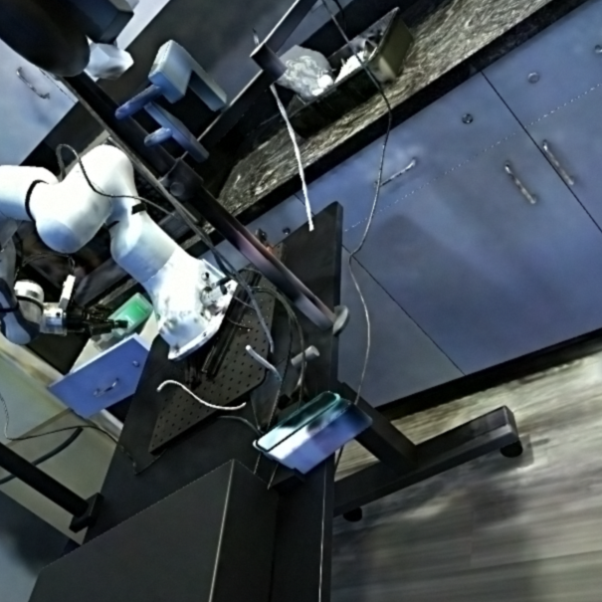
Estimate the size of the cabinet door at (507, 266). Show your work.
Actual size ≈ 49.8 cm
Edges: (423, 330), (583, 209)
Size in the image = √((583 − 423)² + (330 − 209)²) = 201 px
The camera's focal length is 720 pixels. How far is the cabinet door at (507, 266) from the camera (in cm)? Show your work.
Depth = focal length × actual size ÷ size in the image = 720 × 49.8 ÷ 201 = 178.4 cm
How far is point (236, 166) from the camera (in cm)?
212.6
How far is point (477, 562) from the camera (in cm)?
161.7
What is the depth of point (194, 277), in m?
1.429
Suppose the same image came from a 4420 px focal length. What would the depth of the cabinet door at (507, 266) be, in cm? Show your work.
Depth = focal length × actual size ÷ size in the image = 4420 × 49.8 ÷ 201 = 1095.1 cm
